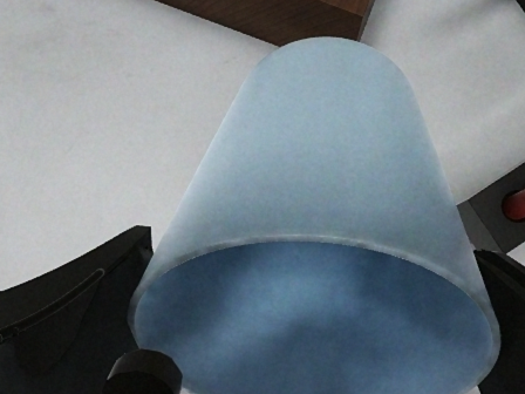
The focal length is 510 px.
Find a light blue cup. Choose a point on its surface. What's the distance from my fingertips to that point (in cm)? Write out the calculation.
Where the fingertips would meet: at (313, 278), depth: about 12.5 cm
Light blue cup: at (328, 282), depth: about 15.6 cm
Forward = object depth - fingertip depth = 15.6 - 12.5 = 3.1 cm
Right of the fingertips: about 0.6 cm
Down from the fingertips: about 0.3 cm
Distance = sqrt(forward^2 + right^2 + down^2) = sqrt(3.1^2 + 0.6^2 + 0.3^2) = 3.2 cm
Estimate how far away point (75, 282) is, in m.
0.087
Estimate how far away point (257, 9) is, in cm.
18.7
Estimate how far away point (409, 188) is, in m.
0.092
